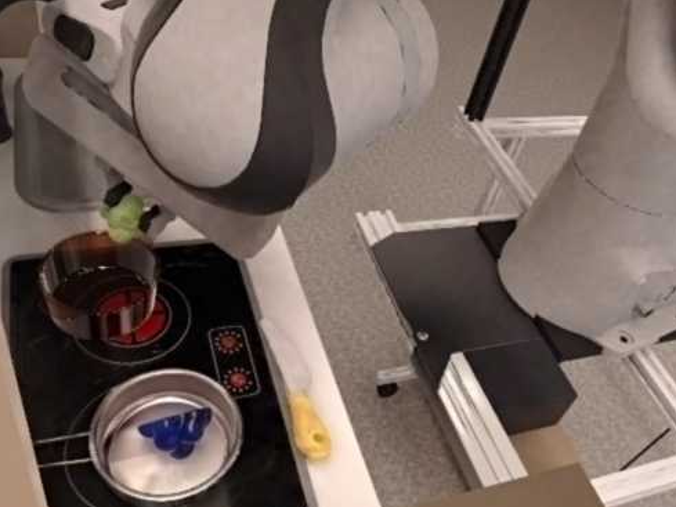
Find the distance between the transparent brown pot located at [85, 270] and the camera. ~57.5 centimetres.
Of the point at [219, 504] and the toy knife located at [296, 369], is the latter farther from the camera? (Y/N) Y.
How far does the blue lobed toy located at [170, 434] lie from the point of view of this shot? ~45.2 centimetres.
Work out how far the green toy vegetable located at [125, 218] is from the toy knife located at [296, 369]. ~17.5 centimetres.
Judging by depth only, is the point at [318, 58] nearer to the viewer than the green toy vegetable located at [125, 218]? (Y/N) Y.
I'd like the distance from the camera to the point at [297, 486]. ~47.7 centimetres.
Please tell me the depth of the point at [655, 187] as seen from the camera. ~50.7 centimetres.
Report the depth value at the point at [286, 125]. ~27.1 centimetres.
